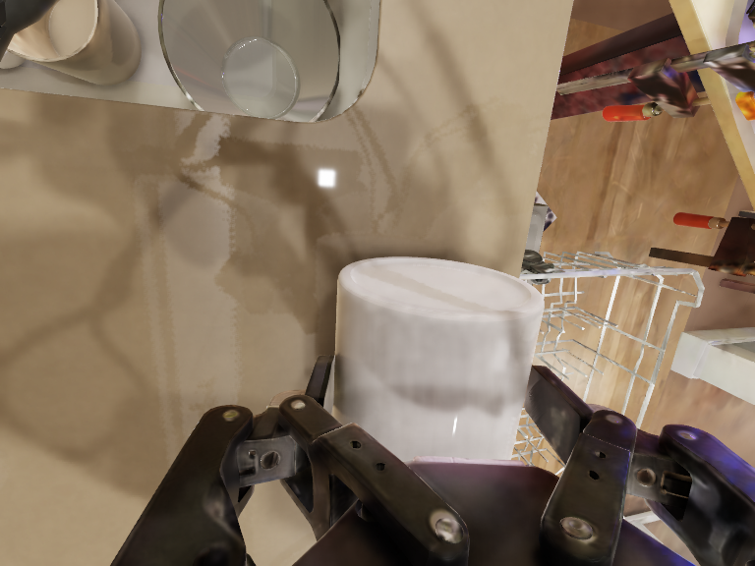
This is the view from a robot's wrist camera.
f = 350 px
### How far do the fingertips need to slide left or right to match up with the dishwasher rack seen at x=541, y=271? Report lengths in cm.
17.1cm to the right.

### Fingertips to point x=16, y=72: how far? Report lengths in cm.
39.8cm.

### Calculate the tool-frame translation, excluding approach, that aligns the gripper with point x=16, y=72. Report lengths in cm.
31.6cm to the left; 18.2cm up.

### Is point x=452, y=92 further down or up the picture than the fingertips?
Up.

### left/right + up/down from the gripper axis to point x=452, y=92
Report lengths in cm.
1.3cm to the right; 12.8cm up.

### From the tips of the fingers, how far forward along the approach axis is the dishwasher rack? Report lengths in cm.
24.5cm.

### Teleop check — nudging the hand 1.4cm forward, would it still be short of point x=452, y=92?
Yes.

